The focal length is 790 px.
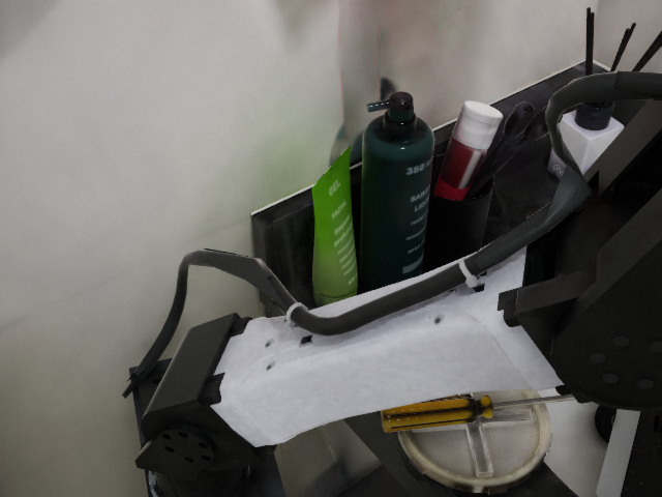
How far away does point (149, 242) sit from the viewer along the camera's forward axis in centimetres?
60.7

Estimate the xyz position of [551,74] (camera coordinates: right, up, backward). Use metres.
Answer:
(0.226, 0.179, -0.805)

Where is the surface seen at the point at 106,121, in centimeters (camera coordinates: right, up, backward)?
(-15.0, 8.4, -52.2)

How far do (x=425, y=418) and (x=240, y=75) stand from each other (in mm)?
286

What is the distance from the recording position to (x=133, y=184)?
56.6 centimetres

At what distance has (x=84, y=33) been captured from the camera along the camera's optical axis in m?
0.48

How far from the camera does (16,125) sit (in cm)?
48.5

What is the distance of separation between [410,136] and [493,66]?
0.19m

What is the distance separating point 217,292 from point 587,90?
456mm

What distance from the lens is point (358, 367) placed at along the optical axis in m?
0.39

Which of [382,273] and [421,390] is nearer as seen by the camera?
[421,390]

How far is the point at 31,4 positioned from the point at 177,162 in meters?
0.16

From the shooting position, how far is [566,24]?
770 mm

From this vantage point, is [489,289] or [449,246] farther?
[449,246]

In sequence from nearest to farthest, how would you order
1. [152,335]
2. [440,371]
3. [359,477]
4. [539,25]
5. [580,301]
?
1. [580,301]
2. [440,371]
3. [152,335]
4. [539,25]
5. [359,477]

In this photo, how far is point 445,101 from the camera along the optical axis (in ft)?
2.38

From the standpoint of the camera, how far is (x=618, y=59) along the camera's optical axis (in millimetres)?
690
